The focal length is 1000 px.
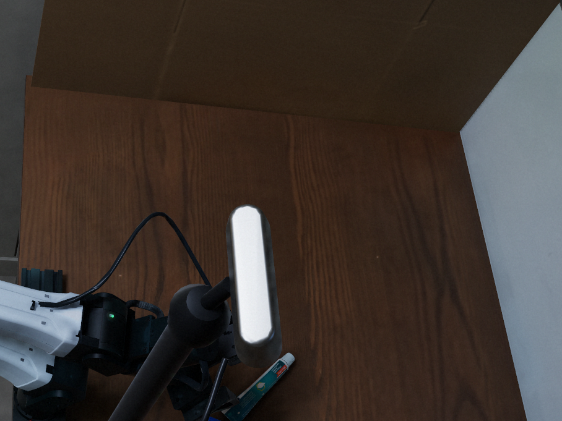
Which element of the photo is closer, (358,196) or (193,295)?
(193,295)

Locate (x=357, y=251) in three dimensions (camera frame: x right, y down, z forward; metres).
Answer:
(0.128, 0.068, 1.687)

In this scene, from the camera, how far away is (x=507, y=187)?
1.723 metres

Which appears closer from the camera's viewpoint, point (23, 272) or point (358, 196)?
point (23, 272)

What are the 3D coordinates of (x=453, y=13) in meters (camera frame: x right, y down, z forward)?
(0.276, -0.315, 1.607)

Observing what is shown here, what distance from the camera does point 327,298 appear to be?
1.622 meters

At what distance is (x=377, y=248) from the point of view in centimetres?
170.3

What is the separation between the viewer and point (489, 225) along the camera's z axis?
1.771 metres

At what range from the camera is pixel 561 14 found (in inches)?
63.19

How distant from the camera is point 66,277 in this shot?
4.921ft

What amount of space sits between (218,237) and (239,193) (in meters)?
0.096

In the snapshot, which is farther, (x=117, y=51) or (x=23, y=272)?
(x=117, y=51)

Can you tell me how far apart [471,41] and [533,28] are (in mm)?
101

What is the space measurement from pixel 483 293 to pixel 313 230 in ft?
1.023

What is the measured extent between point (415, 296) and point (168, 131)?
0.499 metres

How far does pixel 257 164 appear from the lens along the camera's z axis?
5.635ft

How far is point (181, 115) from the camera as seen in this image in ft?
5.648
